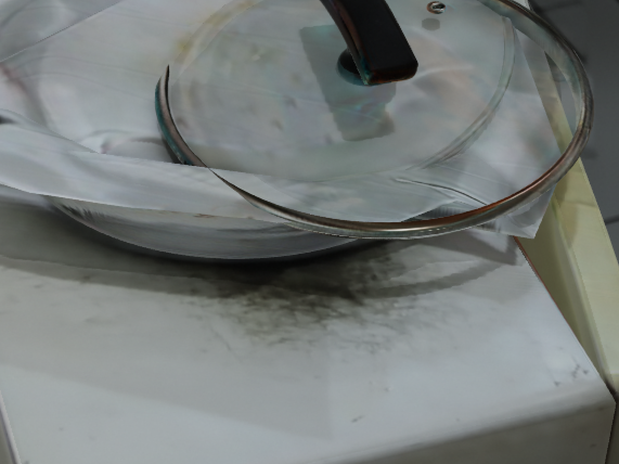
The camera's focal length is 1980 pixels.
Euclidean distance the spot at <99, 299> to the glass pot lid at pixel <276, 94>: 0.145 m
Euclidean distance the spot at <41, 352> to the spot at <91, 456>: 0.076 m
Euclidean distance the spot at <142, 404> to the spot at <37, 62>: 0.219 m
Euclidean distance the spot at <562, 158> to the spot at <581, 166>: 0.099 m
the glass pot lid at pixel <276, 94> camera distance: 1.061 m
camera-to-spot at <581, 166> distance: 1.135 m
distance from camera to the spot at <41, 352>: 1.010 m
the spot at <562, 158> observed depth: 1.039 m
